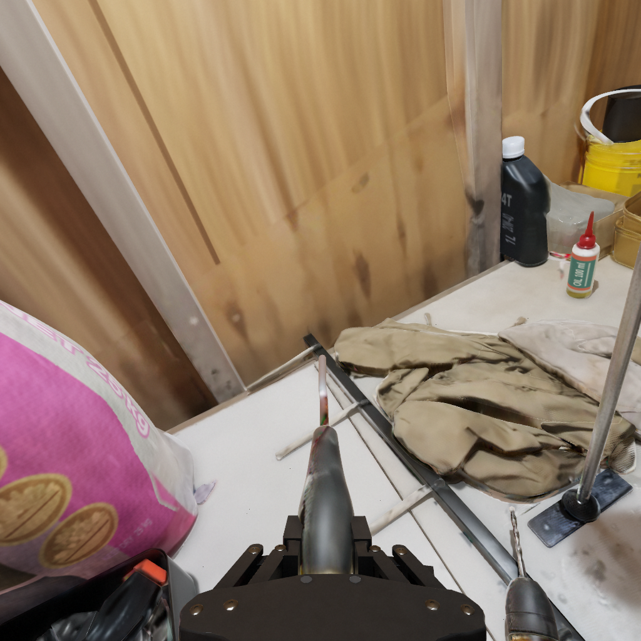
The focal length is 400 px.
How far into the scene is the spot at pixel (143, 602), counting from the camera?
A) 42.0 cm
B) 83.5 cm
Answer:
A)
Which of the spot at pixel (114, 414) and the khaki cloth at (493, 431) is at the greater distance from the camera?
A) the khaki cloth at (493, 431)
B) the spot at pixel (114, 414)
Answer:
A)
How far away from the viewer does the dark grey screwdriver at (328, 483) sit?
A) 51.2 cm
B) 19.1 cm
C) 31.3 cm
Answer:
B)
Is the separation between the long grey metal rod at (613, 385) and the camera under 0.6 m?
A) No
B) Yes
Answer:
B)
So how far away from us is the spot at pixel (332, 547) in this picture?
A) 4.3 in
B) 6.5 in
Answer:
B)
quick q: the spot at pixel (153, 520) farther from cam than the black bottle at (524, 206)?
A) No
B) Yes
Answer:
A)
